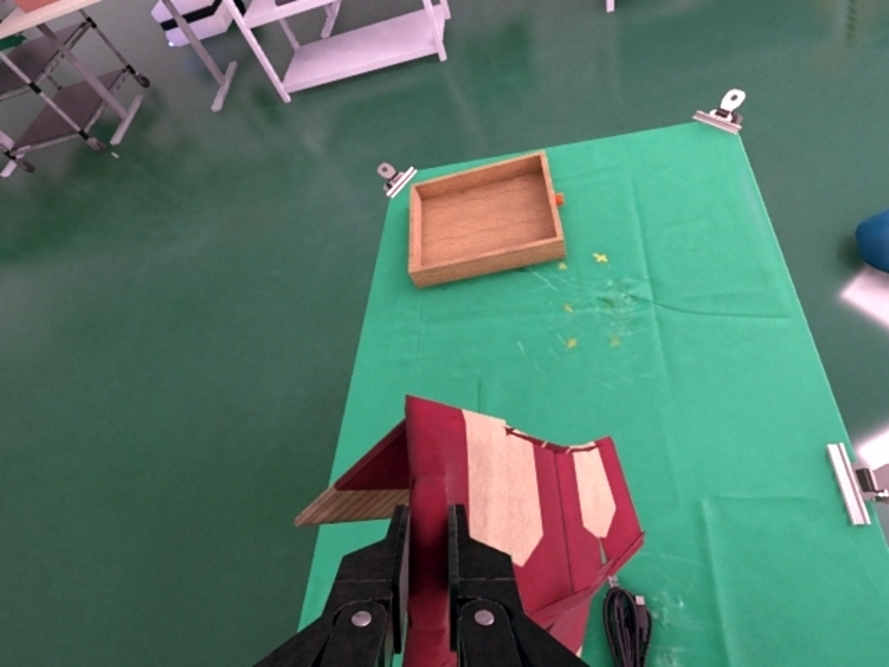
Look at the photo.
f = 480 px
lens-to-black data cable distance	45cm.
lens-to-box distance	83cm.
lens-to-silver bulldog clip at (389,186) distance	94cm.
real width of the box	25cm.
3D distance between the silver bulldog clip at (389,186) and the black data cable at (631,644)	81cm.
